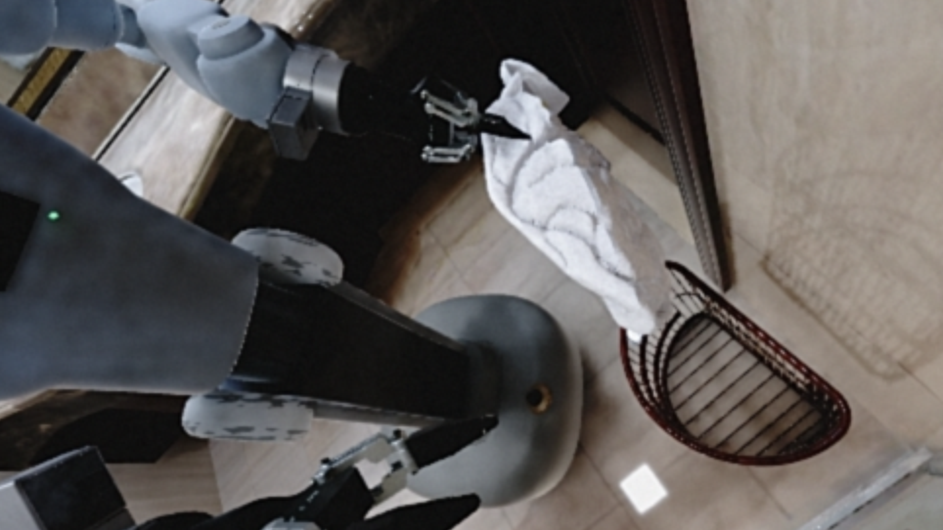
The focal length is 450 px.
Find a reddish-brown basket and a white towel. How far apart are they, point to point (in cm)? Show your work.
Reddish-brown basket: pixel (834, 433), depth ≈ 66.0 cm
White towel: pixel (570, 202), depth ≈ 47.5 cm
Offset across the image ≈ 50.1 cm
Depth offset = 66.0 - 47.5 = 18.5 cm
Distance = sqrt(offset across the image^2 + depth offset^2) = sqrt(50.1^2 + 18.5^2) = 53.4 cm
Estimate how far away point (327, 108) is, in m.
0.46
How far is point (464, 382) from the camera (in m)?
1.04
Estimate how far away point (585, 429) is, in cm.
124.2
